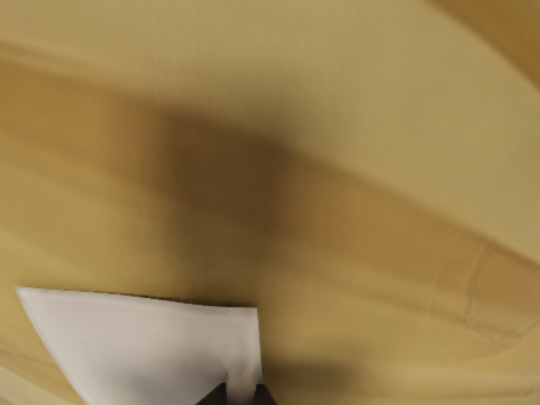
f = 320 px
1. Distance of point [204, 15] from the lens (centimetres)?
about 6.2cm
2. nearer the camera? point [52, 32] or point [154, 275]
point [52, 32]
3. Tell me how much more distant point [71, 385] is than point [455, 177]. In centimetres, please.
about 3.9cm
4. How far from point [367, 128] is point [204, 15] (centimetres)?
about 4.5cm
